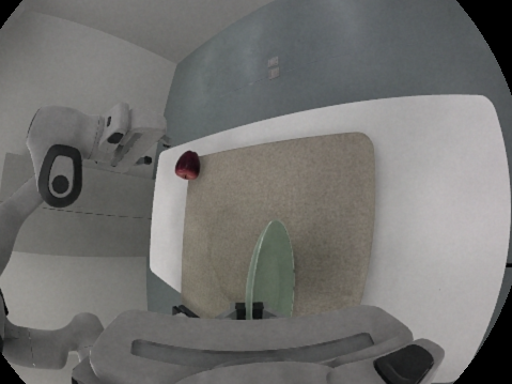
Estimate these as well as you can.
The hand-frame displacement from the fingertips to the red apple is 13 cm left, 22 cm up and 30 cm forward.
